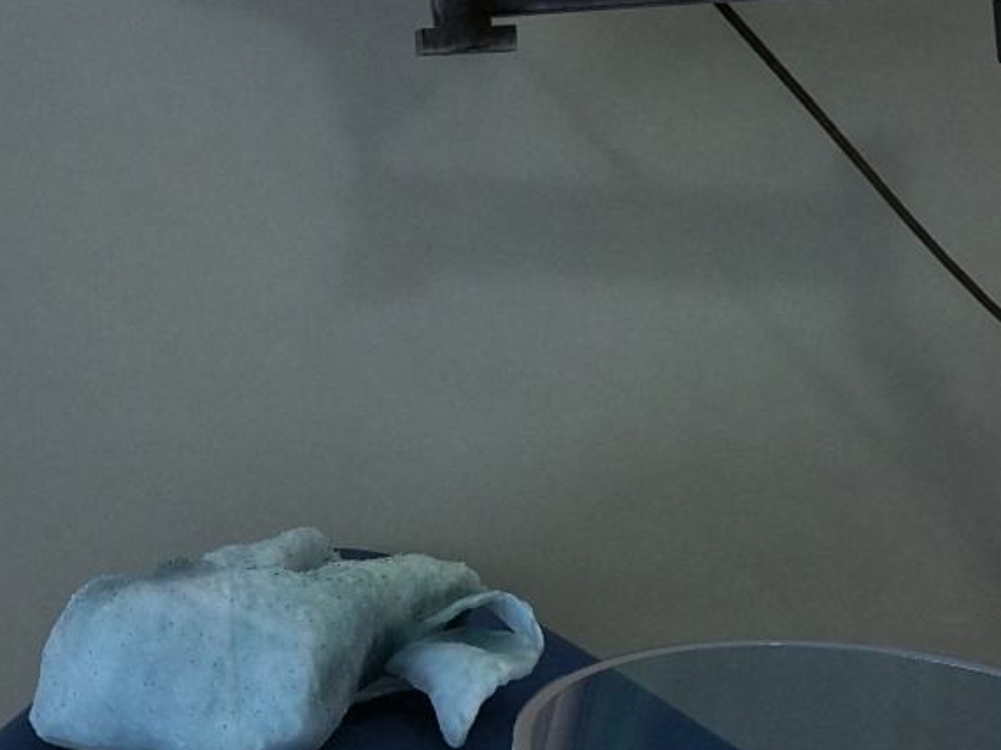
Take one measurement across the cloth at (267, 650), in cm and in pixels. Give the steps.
True size ≈ 14.9 cm
Opposite edges: (38, 680), (534, 617)
Size in pixels = √((534 − 38)² + (680 − 617)²) = 500 px
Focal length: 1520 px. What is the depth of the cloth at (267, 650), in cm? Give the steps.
Depth = focal length × true size / size in pixels = 1520 × 14.9 / 500 = 45.3 cm
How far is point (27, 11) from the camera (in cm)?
62.7
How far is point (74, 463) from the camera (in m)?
0.673
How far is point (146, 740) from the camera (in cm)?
43.5
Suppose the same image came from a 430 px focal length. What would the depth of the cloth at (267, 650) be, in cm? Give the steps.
Depth = focal length × true size / size in pixels = 430 × 14.9 / 500 = 12.8 cm
